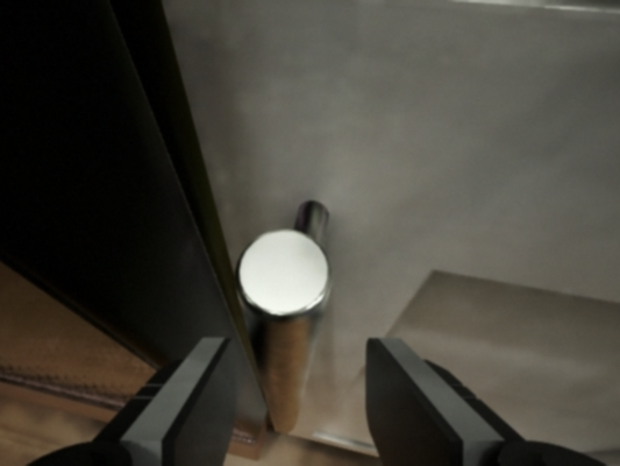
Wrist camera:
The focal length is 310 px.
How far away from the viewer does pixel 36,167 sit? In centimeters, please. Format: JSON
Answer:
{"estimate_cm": 4.3}
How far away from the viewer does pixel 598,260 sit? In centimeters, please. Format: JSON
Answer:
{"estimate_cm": 6.9}
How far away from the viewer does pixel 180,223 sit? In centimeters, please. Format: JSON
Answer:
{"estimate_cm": 8.6}
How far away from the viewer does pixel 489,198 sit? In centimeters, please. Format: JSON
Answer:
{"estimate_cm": 6.1}
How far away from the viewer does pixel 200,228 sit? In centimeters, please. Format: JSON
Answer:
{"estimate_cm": 10.8}
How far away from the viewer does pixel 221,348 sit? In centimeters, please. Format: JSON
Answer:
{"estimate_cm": 6.3}
